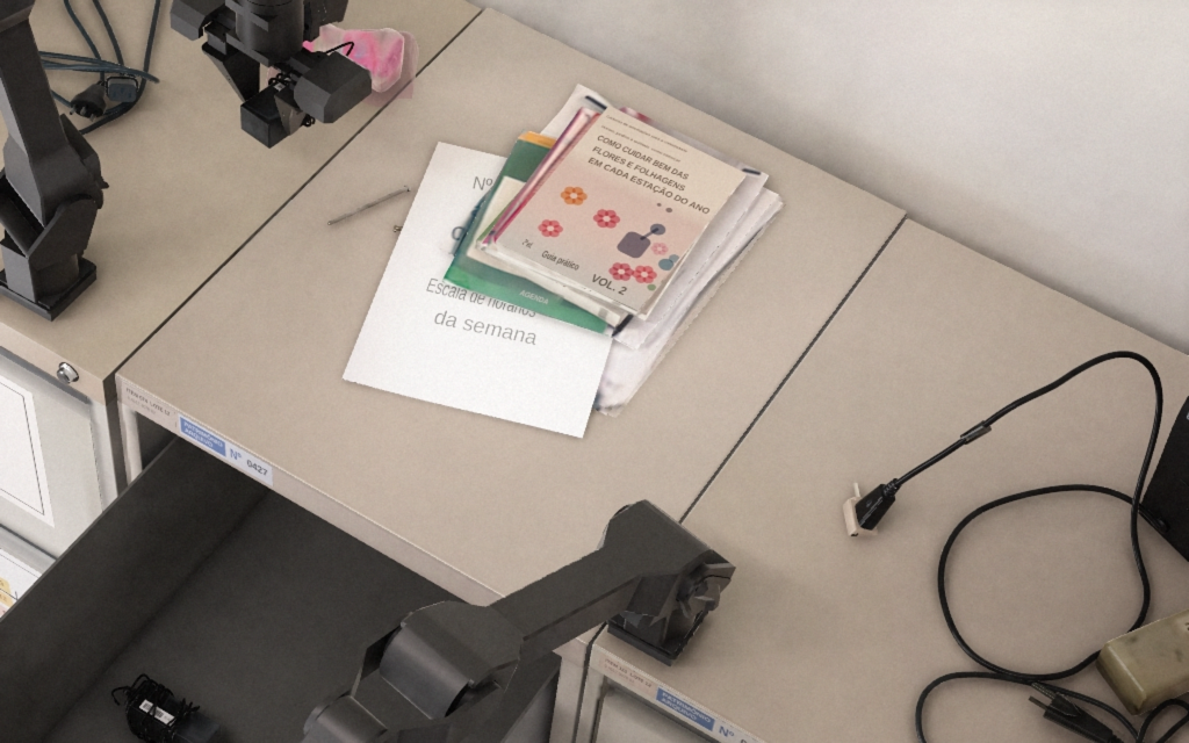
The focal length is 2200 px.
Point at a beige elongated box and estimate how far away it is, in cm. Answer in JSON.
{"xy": [1158, 668], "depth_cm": 174.2}
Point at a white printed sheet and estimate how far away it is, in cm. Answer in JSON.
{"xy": [538, 363], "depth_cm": 191.7}
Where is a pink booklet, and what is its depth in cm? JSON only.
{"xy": [606, 219], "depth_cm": 199.0}
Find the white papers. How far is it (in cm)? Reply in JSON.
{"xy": [617, 370], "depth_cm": 192.7}
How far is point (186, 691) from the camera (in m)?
2.058
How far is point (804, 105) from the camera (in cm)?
207.8
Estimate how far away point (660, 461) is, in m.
1.871
